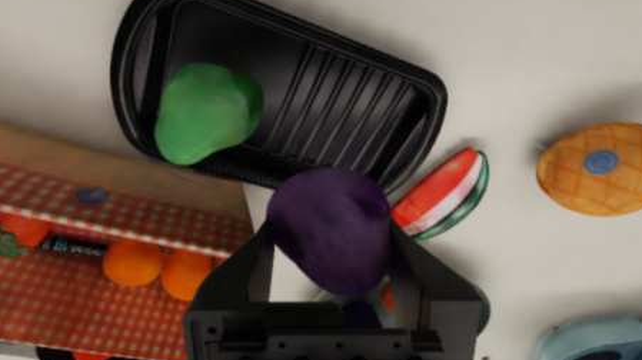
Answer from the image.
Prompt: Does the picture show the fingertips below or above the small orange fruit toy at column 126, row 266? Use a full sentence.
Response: In the picture, the fingertips are above the small orange fruit toy at column 126, row 266.

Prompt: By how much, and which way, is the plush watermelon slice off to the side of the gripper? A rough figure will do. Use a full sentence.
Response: The left/right gap between the gripper fingers and the plush watermelon slice measures 5 inches right.

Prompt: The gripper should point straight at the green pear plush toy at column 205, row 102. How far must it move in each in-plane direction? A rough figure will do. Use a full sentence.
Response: Aiming the tool tip at the green pear plush toy at column 205, row 102 without moving forward requires 3 inches left and 3 inches up.

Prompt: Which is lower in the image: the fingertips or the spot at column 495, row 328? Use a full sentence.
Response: In the image, the spot at column 495, row 328 appears lower than the fingertips.

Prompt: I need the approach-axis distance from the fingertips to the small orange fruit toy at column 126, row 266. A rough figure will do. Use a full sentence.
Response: Along the gripper's pointing direction, the small orange fruit toy at column 126, row 266 lies ahead of the fingertips by 4 inches.

